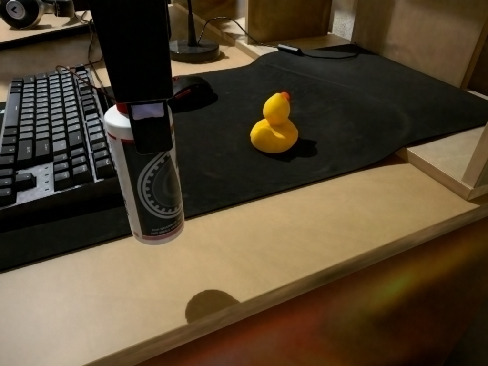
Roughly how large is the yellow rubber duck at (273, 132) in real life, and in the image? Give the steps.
True span ≈ 6.7 cm
Opposite edges: (266, 102), (278, 152)
Apparent span = √((278 − 266)² + (152 − 102)²) = 51 px
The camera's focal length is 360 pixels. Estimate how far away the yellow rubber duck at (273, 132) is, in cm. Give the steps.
Depth = focal length × true span ÷ apparent span = 360 × 6.7 ÷ 51 = 47.3 cm
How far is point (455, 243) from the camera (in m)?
0.451
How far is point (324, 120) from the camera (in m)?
0.554
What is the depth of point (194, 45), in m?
0.807
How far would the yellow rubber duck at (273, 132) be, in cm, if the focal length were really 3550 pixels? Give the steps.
Depth = focal length × true span ÷ apparent span = 3550 × 6.7 ÷ 51 = 466.4 cm
